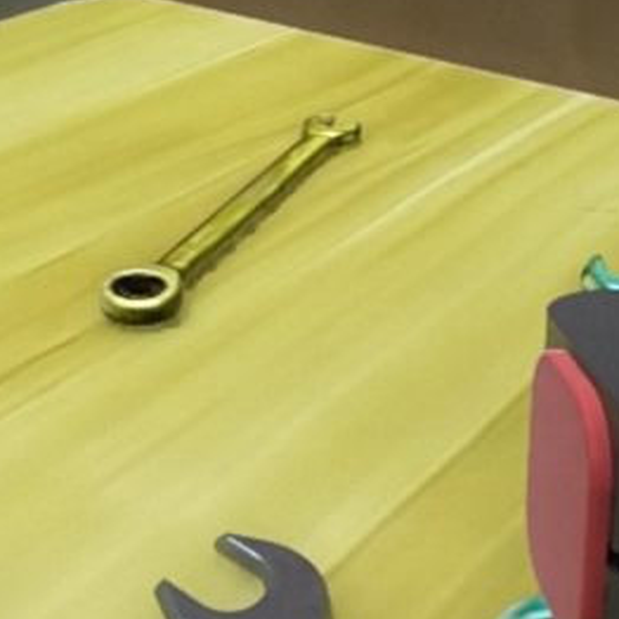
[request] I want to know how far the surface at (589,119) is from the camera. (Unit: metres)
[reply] 0.443
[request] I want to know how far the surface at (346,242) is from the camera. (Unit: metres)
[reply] 0.352
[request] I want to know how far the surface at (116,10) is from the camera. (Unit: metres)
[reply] 0.576
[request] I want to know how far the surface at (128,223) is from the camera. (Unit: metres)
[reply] 0.360
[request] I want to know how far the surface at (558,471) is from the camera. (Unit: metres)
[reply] 0.150
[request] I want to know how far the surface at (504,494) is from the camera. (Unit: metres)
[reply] 0.251
